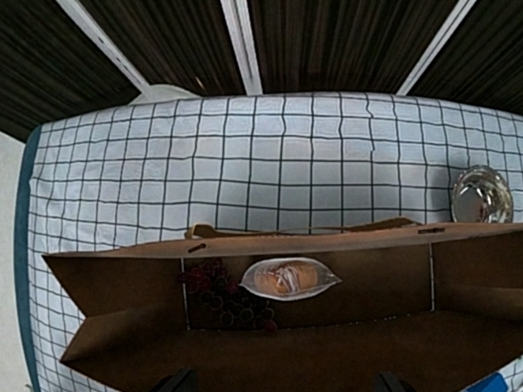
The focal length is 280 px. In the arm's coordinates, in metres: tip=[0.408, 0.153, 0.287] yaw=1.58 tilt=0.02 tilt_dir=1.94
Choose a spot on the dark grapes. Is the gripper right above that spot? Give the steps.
Dark grapes: at (231, 302)
Spot straight below the gripper: (291, 290)
Offset right in the picture ≈ -0.085 m
Offset up in the picture ≈ -0.015 m
Picture right, in the arm's axes = (cos(yaw), sin(yaw)) = (cos(1.58), sin(1.58)) = (-0.009, 1.000)
Picture up, in the arm's axes = (-sin(yaw), cos(yaw)) = (-1.000, -0.009)
Move = offset right × picture right + offset up × picture up = -0.085 × (-0.009, 1.000) + (-0.015) × (-1.000, -0.009) = (0.016, -0.085) m
Goal = tip + move = (0.408, 0.153) + (0.016, -0.085) = (0.424, 0.068) m
Length of the move = √(0.016² + (-0.085)²) = 0.086 m
Lined up (within 0.02 m)? 0.086 ≥ 0.02, so no
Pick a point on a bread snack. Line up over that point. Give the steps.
Bread snack: at (272, 284)
Spot straight below the gripper: (291, 290)
Offset right in the picture ≈ -0.022 m
Offset up in the picture ≈ 0.023 m
Picture right, in the arm's axes = (cos(yaw), sin(yaw)) = (cos(1.58), sin(1.58)) = (-0.009, 1.000)
Picture up, in the arm's axes = (-sin(yaw), cos(yaw)) = (-1.000, -0.009)
Move = offset right × picture right + offset up × picture up = -0.022 × (-0.009, 1.000) + 0.023 × (-1.000, -0.009) = (-0.023, -0.022) m
Goal = tip + move = (0.408, 0.153) + (-0.023, -0.022) = (0.385, 0.131) m
Length of the move = √((-0.023)² + (-0.022)²) = 0.032 m
Lined up before the move (within 0.02 m)? 0.032 ≥ 0.02, so no
